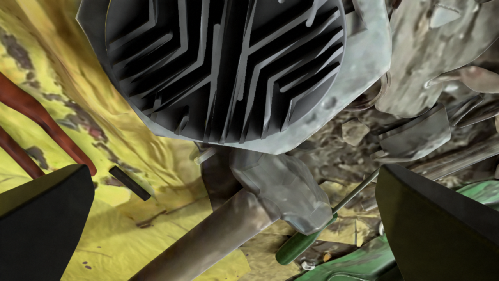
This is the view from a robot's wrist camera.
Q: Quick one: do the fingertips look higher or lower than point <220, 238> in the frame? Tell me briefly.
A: The fingertips are higher in the frame.
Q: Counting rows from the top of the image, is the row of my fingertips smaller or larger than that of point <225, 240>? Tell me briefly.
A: The row number is smaller for the fingertips.
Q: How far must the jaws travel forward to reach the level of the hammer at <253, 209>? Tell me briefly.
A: 173 mm or so.
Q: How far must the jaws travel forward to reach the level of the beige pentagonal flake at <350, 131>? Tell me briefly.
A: 206 mm or so.
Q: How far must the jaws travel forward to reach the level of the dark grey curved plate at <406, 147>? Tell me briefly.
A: 197 mm or so.
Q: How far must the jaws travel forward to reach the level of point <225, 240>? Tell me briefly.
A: 159 mm or so.
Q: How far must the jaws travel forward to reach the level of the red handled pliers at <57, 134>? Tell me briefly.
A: 195 mm or so.
